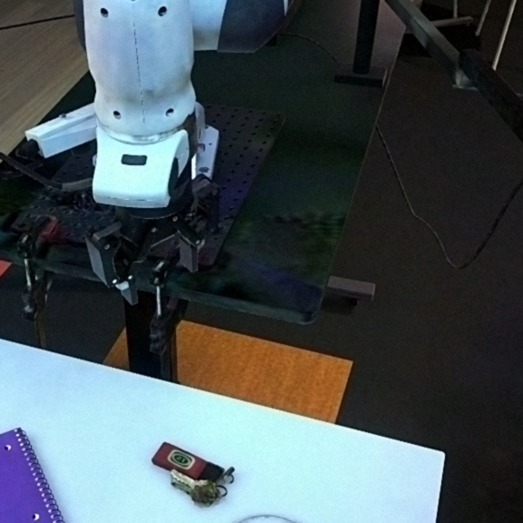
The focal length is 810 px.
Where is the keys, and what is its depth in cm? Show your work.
Pixel: (182, 460)
Edges: (154, 464), (227, 491)
Apparent span = √((227 - 154)² + (491 - 464)²) = 78 px
Actual span ≈ 9.4 cm
Depth = focal length × actual span / apparent span = 810 × 9.4 / 78 = 97.6 cm
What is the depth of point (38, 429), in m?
1.01
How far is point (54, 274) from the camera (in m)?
2.43
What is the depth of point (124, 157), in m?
0.67
